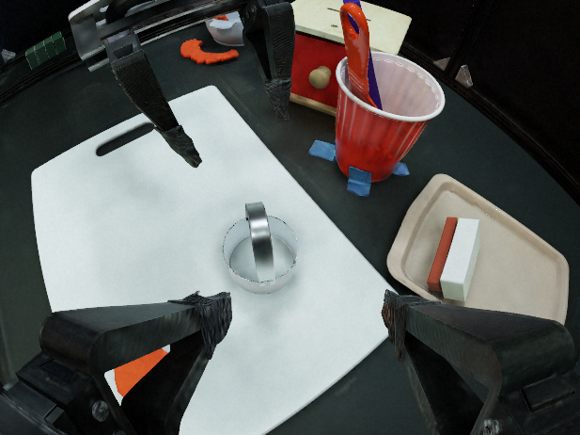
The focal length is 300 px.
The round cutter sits 6.7 cm from the gripper's fingertips.
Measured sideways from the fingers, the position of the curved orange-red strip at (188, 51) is 21.6 cm left.
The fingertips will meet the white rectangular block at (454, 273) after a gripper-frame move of 11.3 cm right, 3.9 cm down and 10.0 cm forward.
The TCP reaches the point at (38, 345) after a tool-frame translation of 25.0 cm left, 9.9 cm down and 1.2 cm forward.
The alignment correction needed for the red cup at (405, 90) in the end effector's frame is 8.9 cm right and 11.9 cm up.
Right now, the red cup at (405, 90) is 24.2 cm from the gripper tips.
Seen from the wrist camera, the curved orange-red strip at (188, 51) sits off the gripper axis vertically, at 21.6 cm up.
